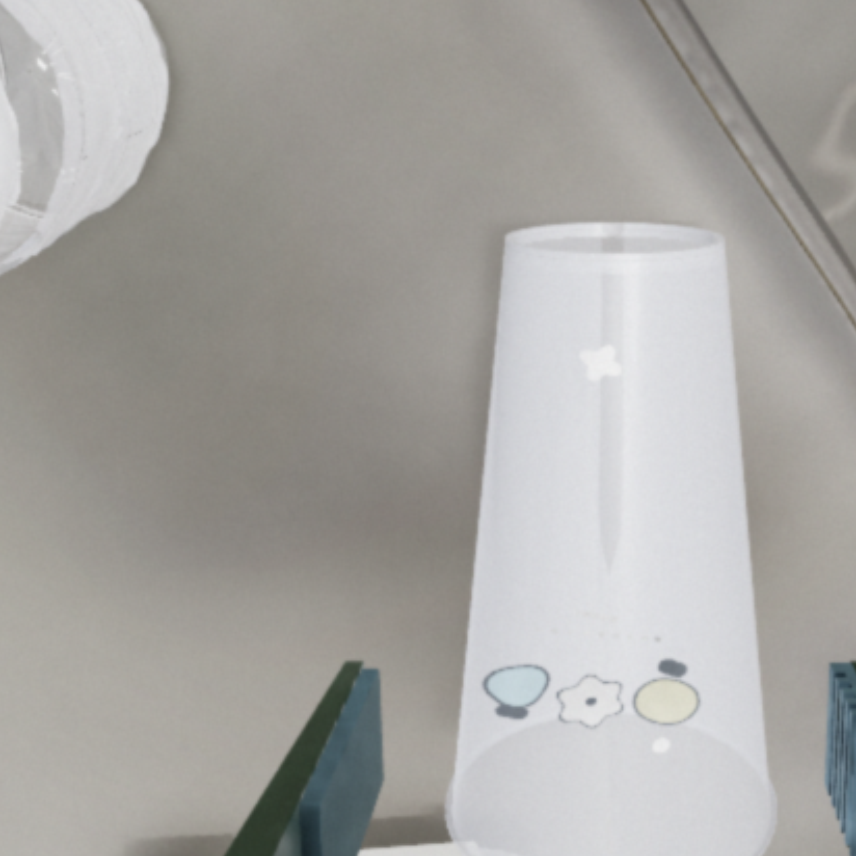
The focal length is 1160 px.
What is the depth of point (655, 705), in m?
0.253
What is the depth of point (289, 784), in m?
0.170
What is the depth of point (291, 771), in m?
0.174
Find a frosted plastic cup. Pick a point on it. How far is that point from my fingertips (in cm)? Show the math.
Where the fingertips would meet: at (606, 724), depth ~ 21.3 cm
Frosted plastic cup: at (572, 746), depth ~ 25.5 cm
Forward = object depth - fingertip depth = 25.5 - 21.3 = 4.2 cm
Right of the fingertips ~ -0.7 cm
Down from the fingertips ~ 1.7 cm
Distance = sqrt(forward**2 + right**2 + down**2) = sqrt(4.2**2 + (-0.7)**2 + 1.7**2) = 4.6 cm
